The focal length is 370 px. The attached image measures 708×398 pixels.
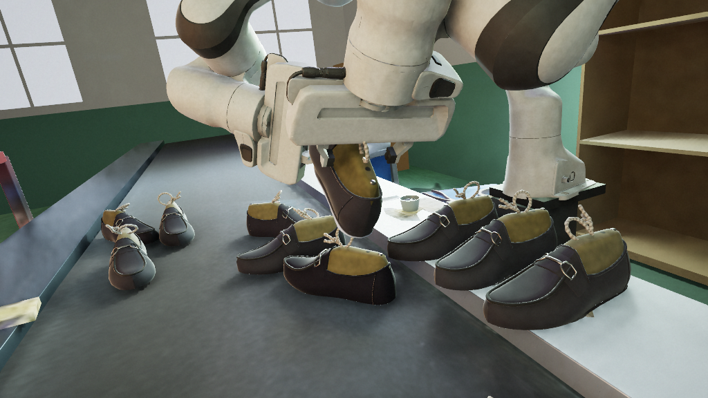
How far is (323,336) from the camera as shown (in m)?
0.55

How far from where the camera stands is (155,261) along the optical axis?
2.924ft

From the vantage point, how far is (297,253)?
0.76 metres

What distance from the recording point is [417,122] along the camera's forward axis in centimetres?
45.1

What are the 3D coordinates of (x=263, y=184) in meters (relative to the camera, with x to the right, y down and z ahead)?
(-0.379, -0.063, 1.556)

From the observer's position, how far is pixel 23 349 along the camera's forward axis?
60.1cm

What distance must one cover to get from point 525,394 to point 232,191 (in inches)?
50.98

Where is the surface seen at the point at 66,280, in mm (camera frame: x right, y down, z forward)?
(-654, 186, 841)

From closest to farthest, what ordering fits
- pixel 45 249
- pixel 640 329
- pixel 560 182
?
pixel 640 329
pixel 560 182
pixel 45 249

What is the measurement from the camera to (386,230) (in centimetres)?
82.1

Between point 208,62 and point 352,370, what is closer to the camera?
point 352,370

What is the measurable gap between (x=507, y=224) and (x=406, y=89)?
31.8cm

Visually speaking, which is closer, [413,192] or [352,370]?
[352,370]

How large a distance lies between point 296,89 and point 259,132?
232 millimetres

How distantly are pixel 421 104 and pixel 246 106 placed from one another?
0.958ft

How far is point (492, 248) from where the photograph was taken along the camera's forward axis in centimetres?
56.2

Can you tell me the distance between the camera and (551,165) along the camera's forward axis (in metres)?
0.83
